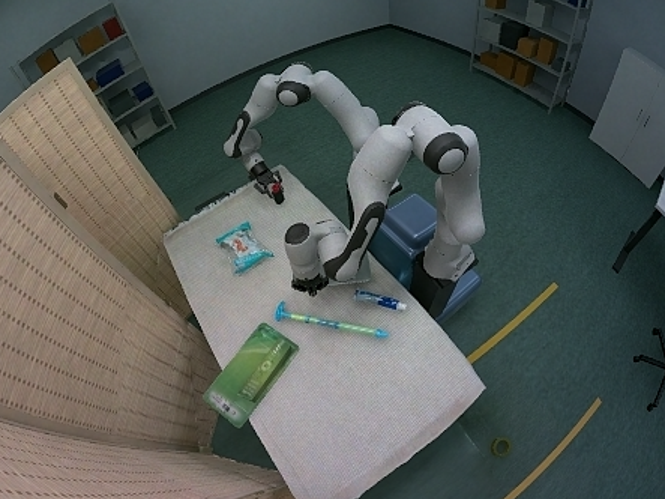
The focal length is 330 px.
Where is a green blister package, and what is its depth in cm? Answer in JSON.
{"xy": [254, 376], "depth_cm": 108.1}
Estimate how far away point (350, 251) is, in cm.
79.7
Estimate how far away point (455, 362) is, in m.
1.035
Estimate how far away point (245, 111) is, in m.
1.126
